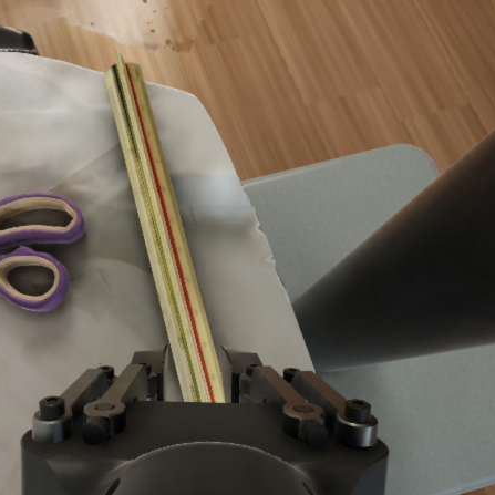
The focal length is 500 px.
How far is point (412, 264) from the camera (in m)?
0.349
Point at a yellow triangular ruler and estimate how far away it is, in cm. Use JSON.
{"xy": [151, 188], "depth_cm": 30.2}
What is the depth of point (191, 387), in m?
0.294
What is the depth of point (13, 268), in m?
0.327
